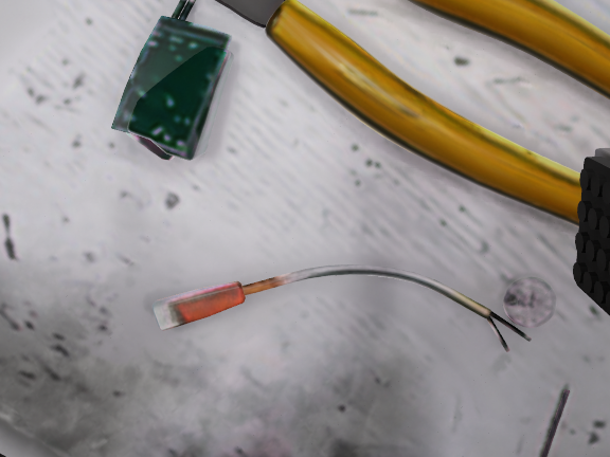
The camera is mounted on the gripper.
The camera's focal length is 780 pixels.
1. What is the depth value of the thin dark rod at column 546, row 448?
I'd say 22.1 centimetres.
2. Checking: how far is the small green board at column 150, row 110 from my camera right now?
Depth: 18.7 centimetres.
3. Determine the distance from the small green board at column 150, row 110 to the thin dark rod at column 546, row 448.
Around 14.2 centimetres.
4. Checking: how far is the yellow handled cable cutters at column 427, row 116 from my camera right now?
Estimated at 19.6 centimetres.
